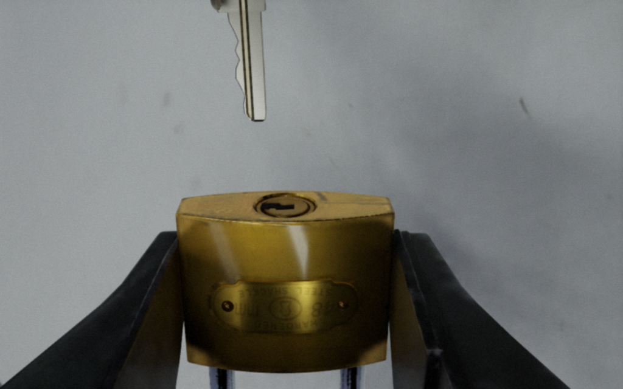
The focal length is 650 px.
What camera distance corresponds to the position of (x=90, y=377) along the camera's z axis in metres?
0.107

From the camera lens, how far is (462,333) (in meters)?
0.119

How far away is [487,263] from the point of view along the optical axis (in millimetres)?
276

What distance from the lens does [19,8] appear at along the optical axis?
382mm

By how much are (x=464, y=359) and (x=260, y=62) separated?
0.212ft

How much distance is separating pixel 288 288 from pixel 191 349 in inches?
1.18

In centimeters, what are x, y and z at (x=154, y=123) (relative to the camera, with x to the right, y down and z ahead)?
(-8.4, -3.8, 34.9)

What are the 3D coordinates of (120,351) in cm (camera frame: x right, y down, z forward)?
(-3.3, 2.7, 11.4)

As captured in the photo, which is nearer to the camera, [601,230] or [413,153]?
[601,230]

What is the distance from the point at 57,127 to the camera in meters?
0.386

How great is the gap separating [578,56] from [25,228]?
341 millimetres

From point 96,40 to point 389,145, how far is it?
0.179 metres

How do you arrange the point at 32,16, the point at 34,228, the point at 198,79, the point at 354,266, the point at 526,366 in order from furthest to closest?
the point at 34,228, the point at 32,16, the point at 198,79, the point at 354,266, the point at 526,366

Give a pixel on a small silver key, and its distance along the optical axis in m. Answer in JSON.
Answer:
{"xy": [243, 10], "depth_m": 0.119}

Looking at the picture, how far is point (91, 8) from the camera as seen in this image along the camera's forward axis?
1.164ft

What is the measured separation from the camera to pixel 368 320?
0.151 metres

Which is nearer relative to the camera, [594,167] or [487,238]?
[594,167]

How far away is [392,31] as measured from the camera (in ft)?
0.906
